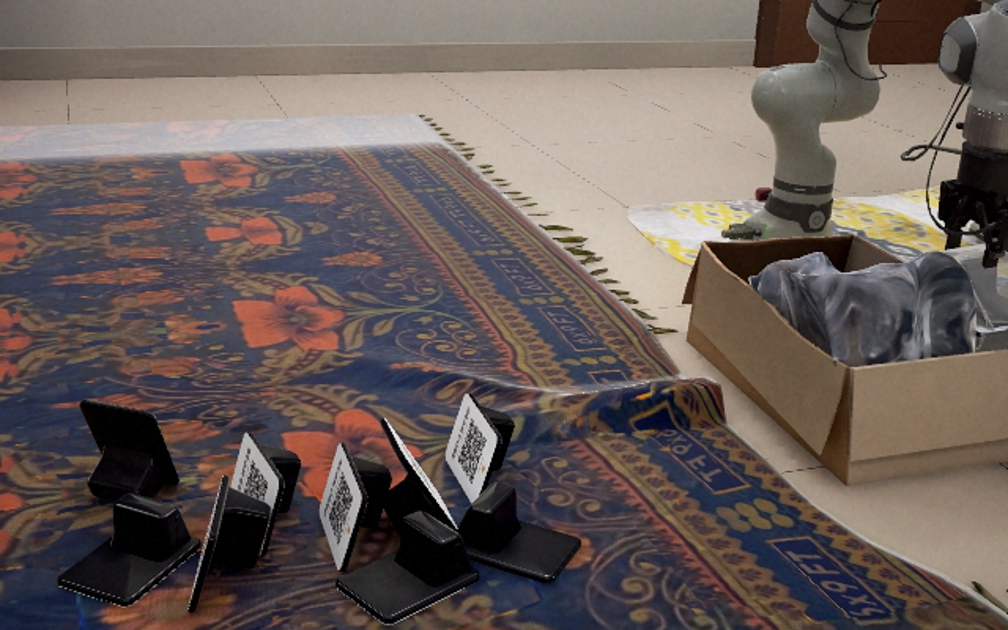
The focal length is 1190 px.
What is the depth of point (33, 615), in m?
1.241
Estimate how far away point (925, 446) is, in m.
1.582
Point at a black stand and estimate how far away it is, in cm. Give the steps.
Pixel: (478, 529)
Endpoints: (469, 505), (558, 576)
Span in the image = sqrt((558 - 469)^2 + (576 - 505)^2) = 114 px
Physical span ≈ 12.8 cm
Depth = focal length * physical span / span in the image = 1190 * 12.8 / 114 = 133.6 cm
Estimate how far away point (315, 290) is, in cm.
214.4
